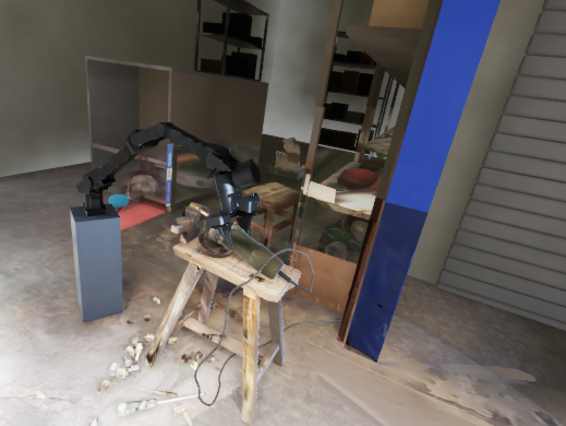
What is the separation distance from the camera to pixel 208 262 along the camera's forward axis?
93.7 cm

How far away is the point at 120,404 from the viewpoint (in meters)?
0.893

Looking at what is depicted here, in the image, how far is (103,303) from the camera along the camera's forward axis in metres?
1.185

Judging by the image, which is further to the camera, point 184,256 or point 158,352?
point 158,352

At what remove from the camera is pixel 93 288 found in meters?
1.141

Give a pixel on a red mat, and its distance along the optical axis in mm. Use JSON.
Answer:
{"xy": [137, 212], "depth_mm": 2075}

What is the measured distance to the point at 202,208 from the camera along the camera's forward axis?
1.043 m

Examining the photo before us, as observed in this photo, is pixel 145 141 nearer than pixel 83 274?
Yes

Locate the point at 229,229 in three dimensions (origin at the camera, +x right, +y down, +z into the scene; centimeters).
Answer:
(-16.1, 4.7, 88.7)

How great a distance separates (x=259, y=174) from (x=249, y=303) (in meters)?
0.361

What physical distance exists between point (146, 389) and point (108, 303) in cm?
39.0

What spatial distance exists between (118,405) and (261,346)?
0.506 m

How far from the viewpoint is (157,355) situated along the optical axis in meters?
1.050

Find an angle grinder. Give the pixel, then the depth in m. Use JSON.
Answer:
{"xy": [252, 249], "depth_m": 0.902}

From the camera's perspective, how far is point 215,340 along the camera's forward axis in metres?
1.088

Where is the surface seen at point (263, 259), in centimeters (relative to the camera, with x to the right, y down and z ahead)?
(-6.7, 12.7, 88.7)

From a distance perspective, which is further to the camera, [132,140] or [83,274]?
[83,274]

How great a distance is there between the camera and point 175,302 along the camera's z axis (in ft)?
3.271

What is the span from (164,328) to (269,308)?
1.140 ft
